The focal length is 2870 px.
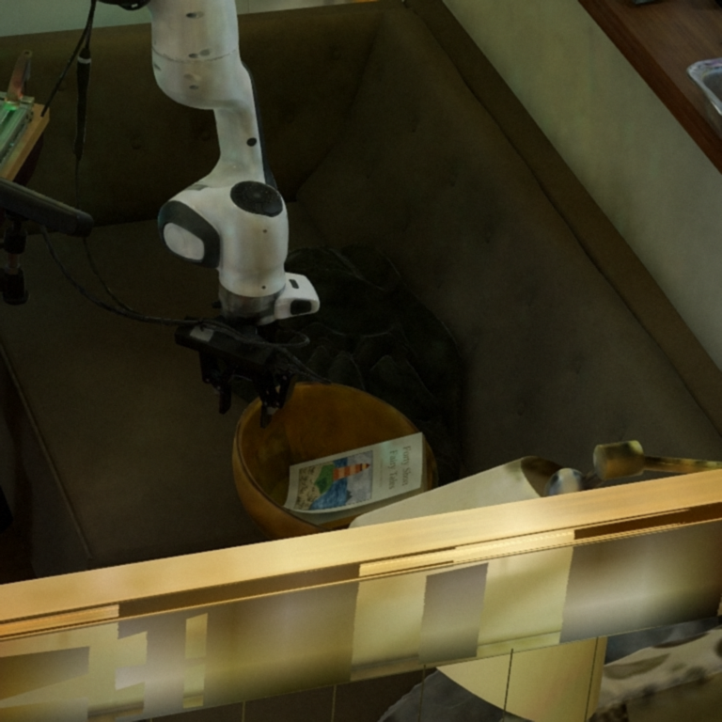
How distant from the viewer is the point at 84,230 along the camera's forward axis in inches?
128.36

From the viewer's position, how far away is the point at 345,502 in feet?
12.648

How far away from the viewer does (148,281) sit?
438.1cm

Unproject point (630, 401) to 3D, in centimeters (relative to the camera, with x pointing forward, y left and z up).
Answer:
(376.9, -35.4, -5.4)

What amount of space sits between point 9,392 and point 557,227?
83.8 centimetres

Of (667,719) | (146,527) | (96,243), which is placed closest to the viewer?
(667,719)

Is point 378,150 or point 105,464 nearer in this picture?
point 105,464

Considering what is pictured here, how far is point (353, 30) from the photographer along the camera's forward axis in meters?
4.522

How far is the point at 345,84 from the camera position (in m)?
4.553

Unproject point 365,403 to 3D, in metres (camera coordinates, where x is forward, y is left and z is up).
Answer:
(3.966, -0.006, -0.059)

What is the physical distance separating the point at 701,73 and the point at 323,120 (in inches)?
42.72

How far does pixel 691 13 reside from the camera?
3.881 metres

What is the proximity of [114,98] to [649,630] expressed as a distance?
1376mm

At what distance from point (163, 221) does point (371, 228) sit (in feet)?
2.451

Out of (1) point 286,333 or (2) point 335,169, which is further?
(2) point 335,169

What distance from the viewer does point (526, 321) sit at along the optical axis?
4.019 metres

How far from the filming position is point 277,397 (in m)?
3.833

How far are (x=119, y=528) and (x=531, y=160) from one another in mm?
869

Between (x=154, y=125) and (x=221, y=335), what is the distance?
2.685 ft

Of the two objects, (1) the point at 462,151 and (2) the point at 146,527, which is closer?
(2) the point at 146,527

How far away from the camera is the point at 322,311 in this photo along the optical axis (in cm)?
422.7

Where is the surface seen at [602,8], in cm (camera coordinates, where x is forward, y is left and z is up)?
(389.4, -32.7, 47.8)

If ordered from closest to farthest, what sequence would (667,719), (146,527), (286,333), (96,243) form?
1. (667,719)
2. (146,527)
3. (286,333)
4. (96,243)
